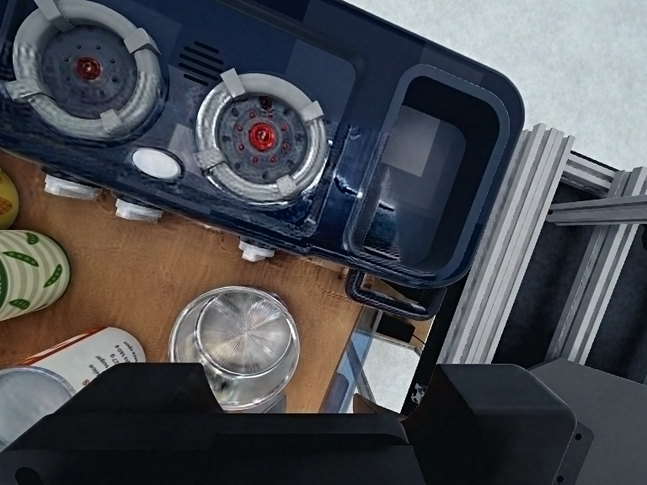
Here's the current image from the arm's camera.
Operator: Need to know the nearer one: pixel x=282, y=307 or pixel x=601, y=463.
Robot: pixel x=282, y=307
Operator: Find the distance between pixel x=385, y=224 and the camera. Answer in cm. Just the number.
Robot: 18.4
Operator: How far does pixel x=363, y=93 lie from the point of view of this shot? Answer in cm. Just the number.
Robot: 14.8
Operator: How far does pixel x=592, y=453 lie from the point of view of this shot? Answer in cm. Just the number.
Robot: 20.7
